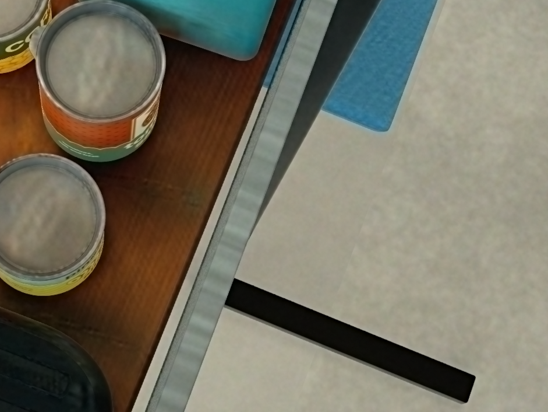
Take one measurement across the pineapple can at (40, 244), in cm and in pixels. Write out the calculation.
Real size ~ 7.9 cm
Edges: (40, 152), (40, 295)
Size in pixels = 295 - 152 = 143 px
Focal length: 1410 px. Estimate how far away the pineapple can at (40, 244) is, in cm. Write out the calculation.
Distance = focal length * real size / size in pixels = 1410 * 7.9 / 143 = 77.9 cm
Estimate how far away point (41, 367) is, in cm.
71.4
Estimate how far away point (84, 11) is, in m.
0.730
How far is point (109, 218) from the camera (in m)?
0.781
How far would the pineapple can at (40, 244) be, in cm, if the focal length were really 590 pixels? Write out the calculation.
Distance = focal length * real size / size in pixels = 590 * 7.9 / 143 = 32.6 cm
